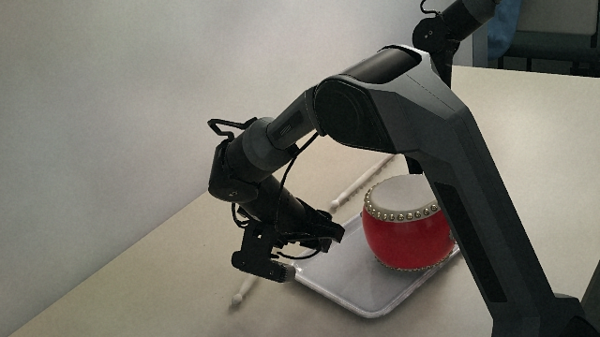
the drumstick at pixel (370, 170) distance from viewpoint (centimeters):
117.7
the spot at (156, 286) z-depth (centimeters):
99.1
distant one of the spot at (456, 297), the spot at (235, 25):
spot at (235, 25)
estimated 3D distance, the drumstick at pixel (370, 170) to the spot at (322, 18) (centimeters):
45.2
the spot at (322, 18) depth (centimeters):
144.7
measured depth of the spot at (2, 188) (centimeters):
89.2
